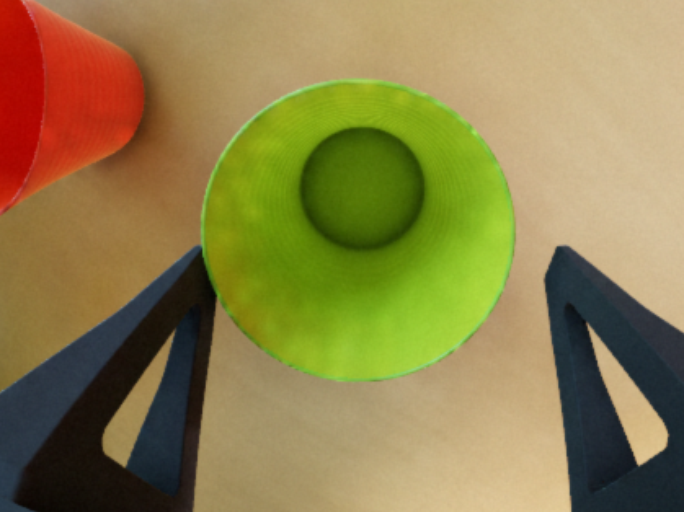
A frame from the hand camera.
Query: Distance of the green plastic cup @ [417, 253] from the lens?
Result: 161 millimetres
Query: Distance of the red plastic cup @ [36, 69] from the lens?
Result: 154 millimetres
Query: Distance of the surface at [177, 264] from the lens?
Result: 100 millimetres
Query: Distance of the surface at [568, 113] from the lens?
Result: 166 millimetres
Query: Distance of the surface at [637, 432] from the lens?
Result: 219 millimetres
